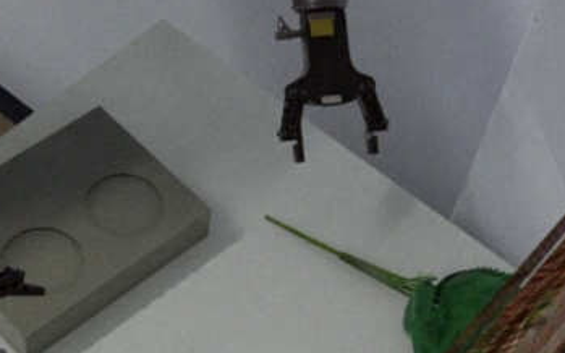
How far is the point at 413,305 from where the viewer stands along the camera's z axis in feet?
4.02

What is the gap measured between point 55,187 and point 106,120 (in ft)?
0.34

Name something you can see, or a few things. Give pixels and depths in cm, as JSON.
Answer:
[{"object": "green artificial leaf sprig", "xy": [455, 293], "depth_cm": 122.5}, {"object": "dark grey box", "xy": [73, 245], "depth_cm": 124.6}]

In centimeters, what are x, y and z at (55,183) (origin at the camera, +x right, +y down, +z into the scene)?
(-23.4, 0.8, 128.6)

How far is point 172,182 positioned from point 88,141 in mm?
102

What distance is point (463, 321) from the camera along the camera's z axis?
1202mm

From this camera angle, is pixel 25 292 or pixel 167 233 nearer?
pixel 25 292

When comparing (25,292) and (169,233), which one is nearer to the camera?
(25,292)

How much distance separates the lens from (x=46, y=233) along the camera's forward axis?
1250mm

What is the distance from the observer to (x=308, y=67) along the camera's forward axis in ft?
4.07

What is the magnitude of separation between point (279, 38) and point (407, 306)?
0.993 ft

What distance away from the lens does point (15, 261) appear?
122.6 cm

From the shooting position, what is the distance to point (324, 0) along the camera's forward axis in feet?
4.03

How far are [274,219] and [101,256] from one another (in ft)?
0.68

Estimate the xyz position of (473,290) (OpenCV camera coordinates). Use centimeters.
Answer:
(18.8, 11.2, 121.3)

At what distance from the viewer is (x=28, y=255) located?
1.23 m

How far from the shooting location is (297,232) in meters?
1.34
